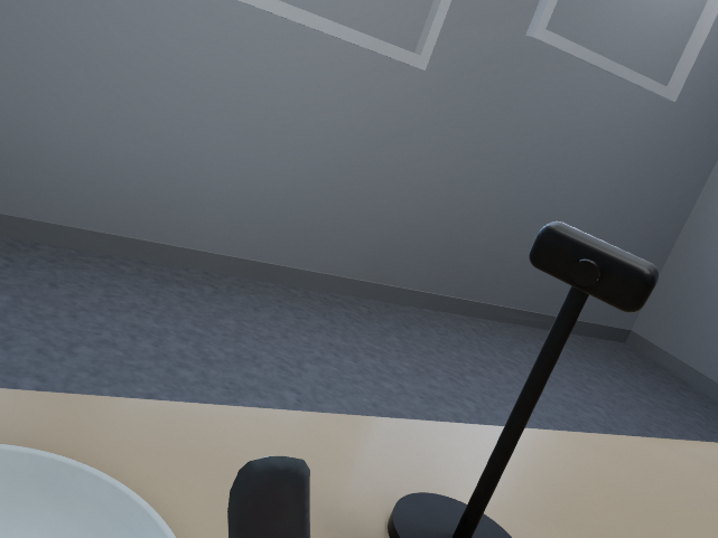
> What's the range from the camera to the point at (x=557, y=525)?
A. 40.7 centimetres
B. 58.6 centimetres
B. 58.6 centimetres
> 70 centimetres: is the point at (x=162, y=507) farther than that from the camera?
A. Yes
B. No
B. No
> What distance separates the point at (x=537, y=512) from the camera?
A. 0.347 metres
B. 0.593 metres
B. 0.593 metres
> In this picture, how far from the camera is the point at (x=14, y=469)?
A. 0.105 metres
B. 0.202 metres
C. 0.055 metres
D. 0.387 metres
D. 0.387 metres
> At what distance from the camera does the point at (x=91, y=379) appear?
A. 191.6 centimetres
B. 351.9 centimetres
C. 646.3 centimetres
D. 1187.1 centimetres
A. 191.6 centimetres
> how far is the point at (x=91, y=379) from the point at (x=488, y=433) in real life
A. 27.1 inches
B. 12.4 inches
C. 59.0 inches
C. 59.0 inches
